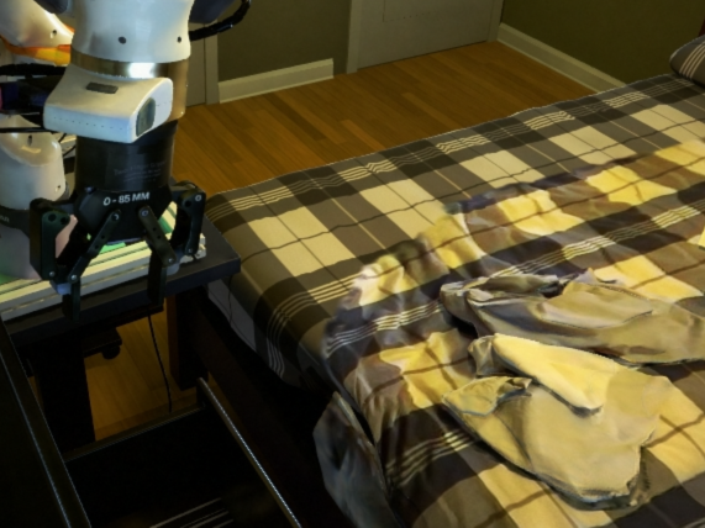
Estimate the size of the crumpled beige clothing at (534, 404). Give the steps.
Physical span ~ 29.3 cm
Edge pixels: (471, 381), (640, 445)
Apparent span = sqrt((640 - 471)**2 + (445 - 381)**2) = 181 px
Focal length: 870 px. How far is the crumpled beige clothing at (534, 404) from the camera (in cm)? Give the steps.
Distance from the camera = focal length * physical span / apparent span = 870 * 29.3 / 181 = 140.8 cm
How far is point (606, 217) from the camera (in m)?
2.07
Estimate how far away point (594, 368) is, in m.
1.59
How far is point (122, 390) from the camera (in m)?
2.42
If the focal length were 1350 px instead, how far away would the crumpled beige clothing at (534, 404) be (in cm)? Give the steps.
Distance from the camera = focal length * physical span / apparent span = 1350 * 29.3 / 181 = 218.5 cm
